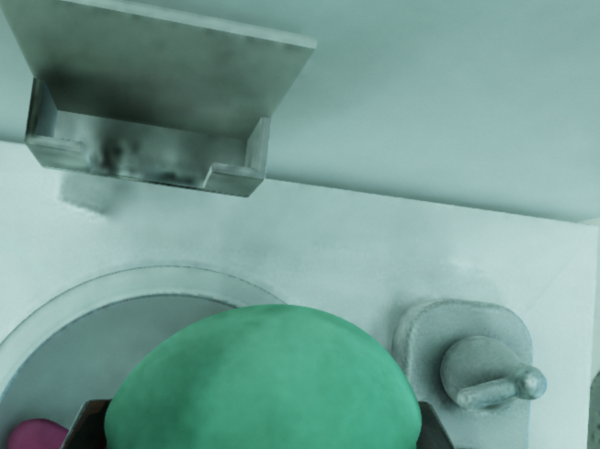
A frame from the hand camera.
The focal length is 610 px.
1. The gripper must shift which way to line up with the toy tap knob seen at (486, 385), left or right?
right
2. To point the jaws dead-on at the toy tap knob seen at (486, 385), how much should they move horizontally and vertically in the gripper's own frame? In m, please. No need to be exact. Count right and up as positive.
0.08, -0.03
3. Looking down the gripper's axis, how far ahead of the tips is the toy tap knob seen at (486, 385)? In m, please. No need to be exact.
0.09
